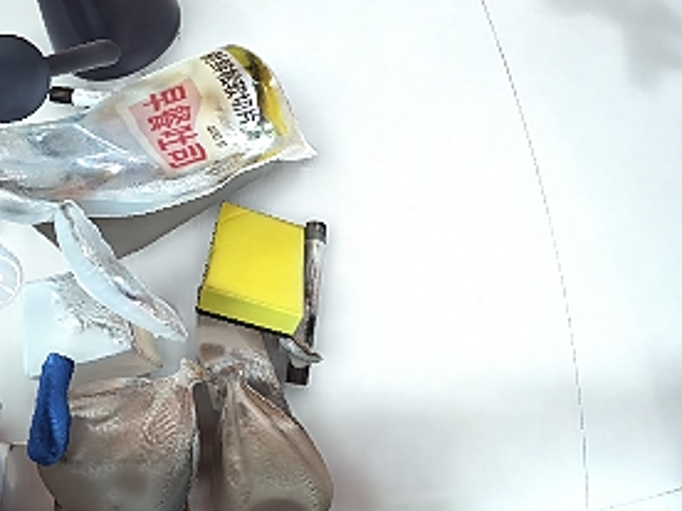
(1) In this photo, does the watering can at (102, 25) lie less than 200 mm from the point the shot was taken from? Return a boolean.
Solution: false
(2) Is the point at (305, 378) more in the foreground than the brown bag at (290, 472)? Return a boolean.
Solution: false
(3) How far is the plastic bag at (117, 324) from me, looking through this camera (mm)?
Solution: 336
(4) distance from camera to the point at (305, 250) (mm)?
Solution: 446
(5) What's the depth of the point at (310, 154) in this frame (mm)?
Solution: 480
(6) Would you say the point at (277, 302) sits under 800 mm away from the camera? Return a boolean.
Solution: true
